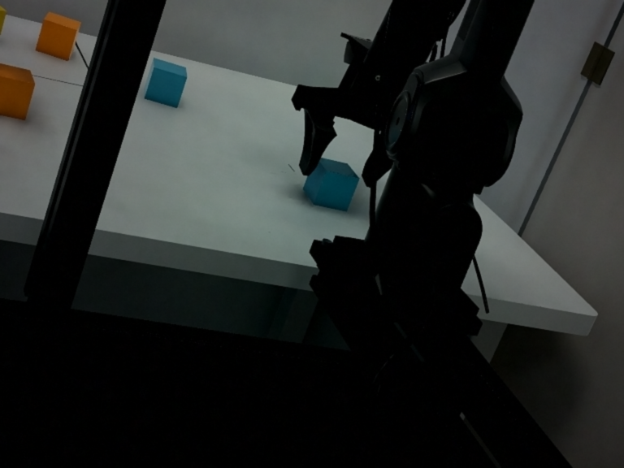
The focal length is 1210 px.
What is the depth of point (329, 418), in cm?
86.5
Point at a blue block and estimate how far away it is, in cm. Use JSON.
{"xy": [334, 176], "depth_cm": 127.2}
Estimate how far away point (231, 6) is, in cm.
161.9
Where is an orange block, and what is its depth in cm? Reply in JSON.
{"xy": [58, 41], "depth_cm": 143.0}
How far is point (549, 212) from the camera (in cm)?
139.9
